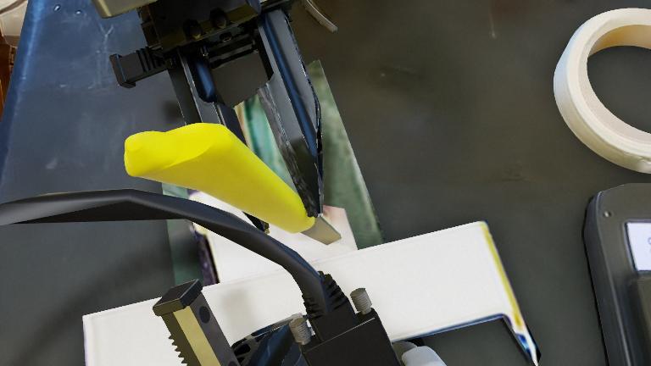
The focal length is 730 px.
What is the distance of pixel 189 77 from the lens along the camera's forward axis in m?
0.271

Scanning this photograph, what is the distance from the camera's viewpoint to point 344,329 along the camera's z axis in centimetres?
19.1

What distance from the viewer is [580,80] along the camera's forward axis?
0.387m

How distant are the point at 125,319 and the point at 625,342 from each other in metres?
0.216

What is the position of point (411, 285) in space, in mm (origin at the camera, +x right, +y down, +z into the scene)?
(39, 46, 329)

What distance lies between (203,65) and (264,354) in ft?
0.364

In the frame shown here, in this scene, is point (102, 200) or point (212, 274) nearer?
point (102, 200)

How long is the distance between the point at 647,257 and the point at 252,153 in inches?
8.25

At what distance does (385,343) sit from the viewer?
0.633 ft

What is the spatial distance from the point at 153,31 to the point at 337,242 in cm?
13.2

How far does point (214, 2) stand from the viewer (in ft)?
0.829

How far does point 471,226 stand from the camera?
34.4cm

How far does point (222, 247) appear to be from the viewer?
1.102 ft

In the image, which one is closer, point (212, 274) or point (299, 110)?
point (299, 110)

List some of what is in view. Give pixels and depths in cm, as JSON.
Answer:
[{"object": "yellow utility knife", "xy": [212, 171], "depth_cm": 21.1}, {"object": "cream masking tape roll", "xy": [585, 113], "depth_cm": 37.8}]

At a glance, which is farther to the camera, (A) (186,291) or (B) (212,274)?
(B) (212,274)

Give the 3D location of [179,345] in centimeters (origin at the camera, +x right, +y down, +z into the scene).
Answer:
(-4.5, 5.0, 22.4)

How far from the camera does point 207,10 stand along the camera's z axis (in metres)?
0.253
